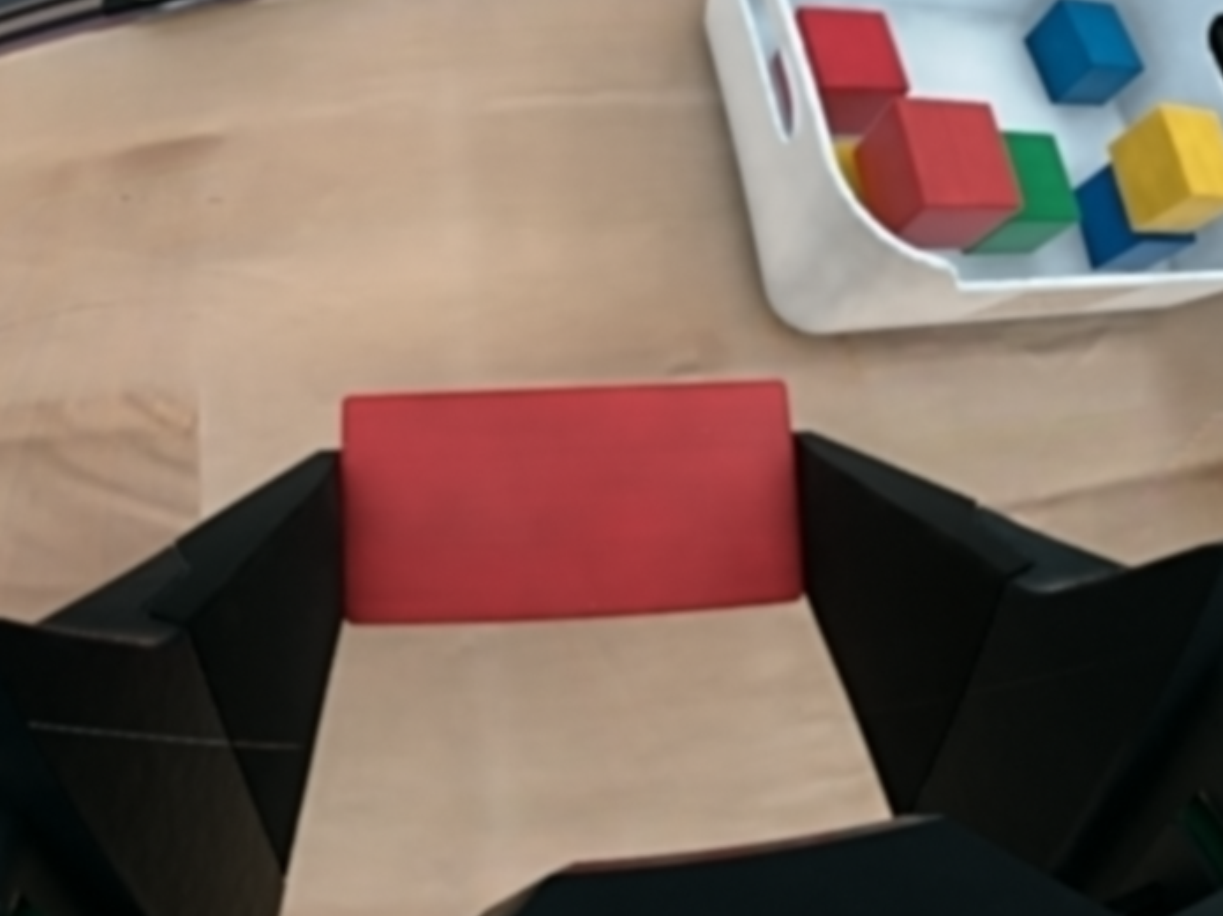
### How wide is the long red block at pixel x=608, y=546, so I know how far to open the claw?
~0.030 m.

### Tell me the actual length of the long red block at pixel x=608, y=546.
~0.059 m.

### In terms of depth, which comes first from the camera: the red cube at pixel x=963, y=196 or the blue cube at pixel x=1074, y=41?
The red cube.

